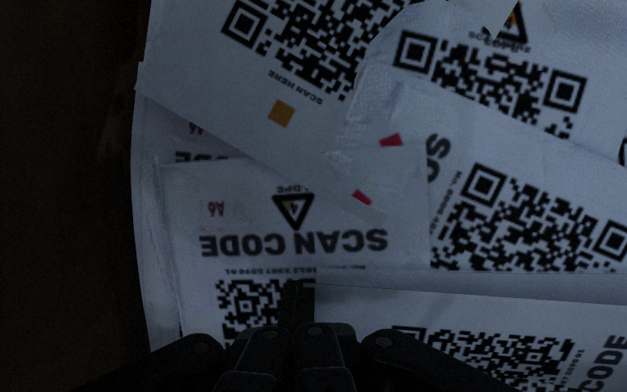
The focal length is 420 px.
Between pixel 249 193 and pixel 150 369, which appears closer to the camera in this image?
pixel 150 369

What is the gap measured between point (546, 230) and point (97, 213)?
0.555ft

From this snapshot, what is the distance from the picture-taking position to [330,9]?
14.7 centimetres

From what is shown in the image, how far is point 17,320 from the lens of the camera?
0.428ft

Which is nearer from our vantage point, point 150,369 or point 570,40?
point 150,369

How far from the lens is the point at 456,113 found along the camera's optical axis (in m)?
0.147

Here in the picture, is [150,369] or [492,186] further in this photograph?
[492,186]

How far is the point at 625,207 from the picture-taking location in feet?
0.499

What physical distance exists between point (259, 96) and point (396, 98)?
1.92 inches

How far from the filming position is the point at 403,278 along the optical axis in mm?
159

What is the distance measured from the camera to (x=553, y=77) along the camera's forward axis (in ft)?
0.479

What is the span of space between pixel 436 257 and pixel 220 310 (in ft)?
0.293

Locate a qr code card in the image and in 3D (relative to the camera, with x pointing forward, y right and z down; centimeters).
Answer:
(295,102), at (15.1, -0.6, -3.4)

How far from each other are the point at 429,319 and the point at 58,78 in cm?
15.6

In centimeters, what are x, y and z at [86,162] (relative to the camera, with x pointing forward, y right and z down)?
(15.9, -8.5, -1.2)

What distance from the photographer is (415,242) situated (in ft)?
0.510

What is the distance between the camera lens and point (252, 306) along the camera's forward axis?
0.562ft

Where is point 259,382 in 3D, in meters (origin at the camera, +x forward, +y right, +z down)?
(0.089, -0.011, 0.039)
